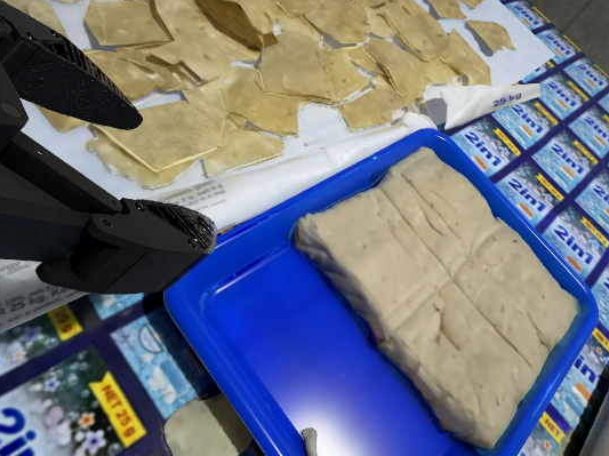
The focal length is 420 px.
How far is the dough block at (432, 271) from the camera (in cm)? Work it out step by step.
True span ≈ 21.0 cm
Endpoints: (367, 190), (528, 389)
Apparent span = √((528 − 367)² + (389 − 190)²) = 256 px
Distance from the camera = focal length × true span ÷ apparent span = 420 × 21.0 ÷ 256 = 34.5 cm
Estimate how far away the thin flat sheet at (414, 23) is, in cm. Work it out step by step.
True span ≈ 9.6 cm
Endpoints: (393, 2), (440, 50)
Apparent span = √((440 − 393)² + (50 − 2)²) = 67 px
Distance from the camera = focal length × true span ÷ apparent span = 420 × 9.6 ÷ 67 = 60.2 cm
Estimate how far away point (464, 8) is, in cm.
66.8
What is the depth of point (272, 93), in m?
0.421
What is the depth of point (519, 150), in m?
0.535
